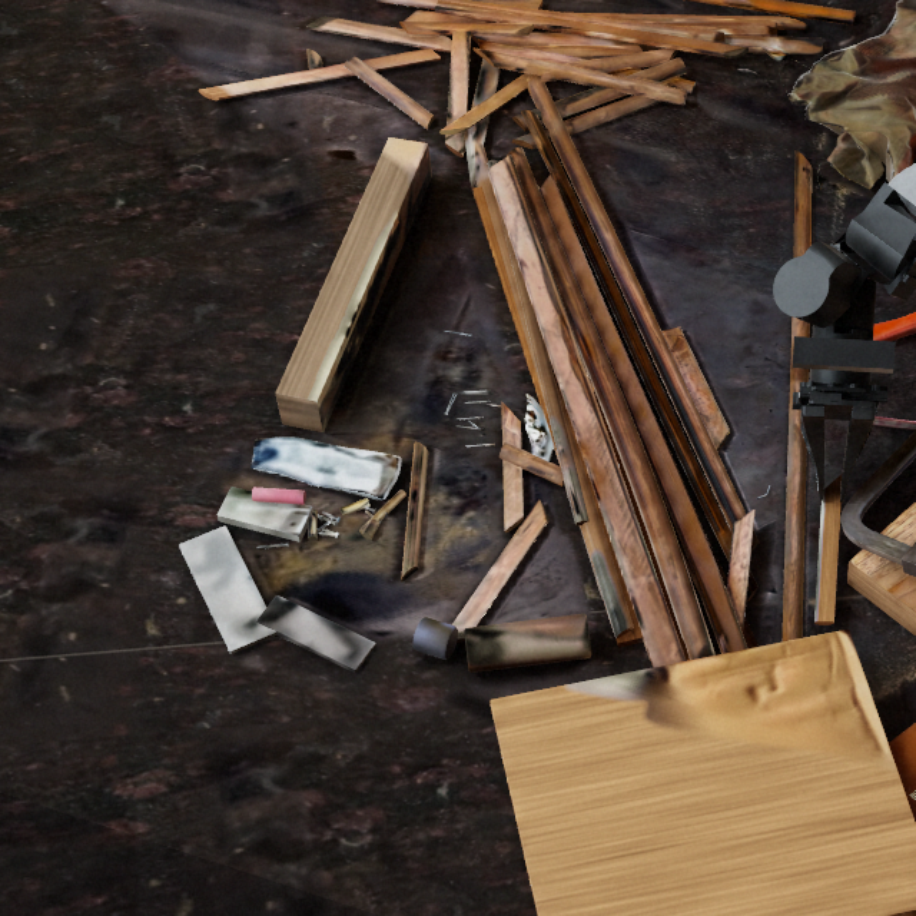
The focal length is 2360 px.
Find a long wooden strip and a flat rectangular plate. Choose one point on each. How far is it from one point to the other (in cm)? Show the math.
Long wooden strip: at (513, 307), depth ≈ 244.8 cm
Flat rectangular plate: at (275, 616), depth ≈ 223.9 cm
Gap across the image ≈ 38.4 cm
Depth gap = 244.8 - 223.9 = 20.9 cm
Distance = sqrt(gap across the image^2 + depth gap^2) = sqrt(38.4^2 + 20.9^2) = 43.7 cm
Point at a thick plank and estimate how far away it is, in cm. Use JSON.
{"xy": [398, 165], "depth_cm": 252.8}
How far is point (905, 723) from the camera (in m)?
2.124
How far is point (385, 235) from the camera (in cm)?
246.7
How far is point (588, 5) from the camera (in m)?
2.736
